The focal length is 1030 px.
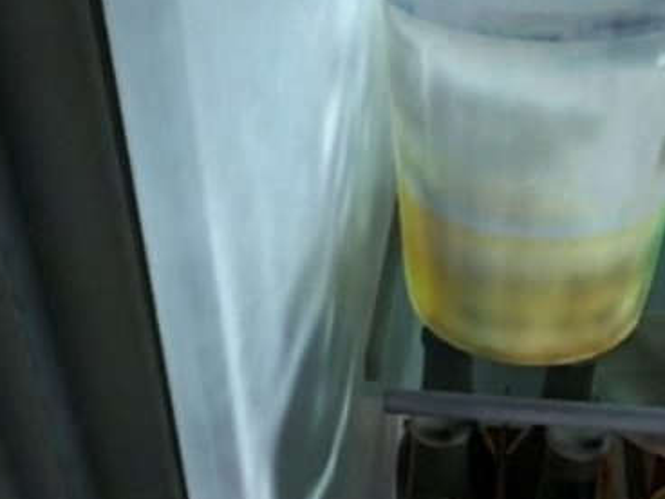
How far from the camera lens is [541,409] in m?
0.341

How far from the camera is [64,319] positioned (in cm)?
19.0

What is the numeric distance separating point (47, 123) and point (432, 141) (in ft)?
0.573

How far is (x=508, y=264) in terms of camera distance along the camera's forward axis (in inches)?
13.12

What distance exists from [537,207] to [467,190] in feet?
0.074

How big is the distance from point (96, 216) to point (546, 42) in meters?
0.154

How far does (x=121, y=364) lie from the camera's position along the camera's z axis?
0.639 feet

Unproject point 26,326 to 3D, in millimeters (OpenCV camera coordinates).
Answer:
(-53, 13, 179)

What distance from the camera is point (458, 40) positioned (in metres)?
0.293

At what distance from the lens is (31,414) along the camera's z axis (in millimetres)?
183

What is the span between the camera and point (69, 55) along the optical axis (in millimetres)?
158

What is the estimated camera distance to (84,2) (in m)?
0.155

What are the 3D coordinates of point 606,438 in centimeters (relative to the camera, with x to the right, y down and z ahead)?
(11.9, 8.2, 44.8)

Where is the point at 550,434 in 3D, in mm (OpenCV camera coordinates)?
(96, 81, 452)

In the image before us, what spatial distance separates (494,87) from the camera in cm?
29.6

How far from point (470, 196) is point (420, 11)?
61mm

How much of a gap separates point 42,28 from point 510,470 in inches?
17.47
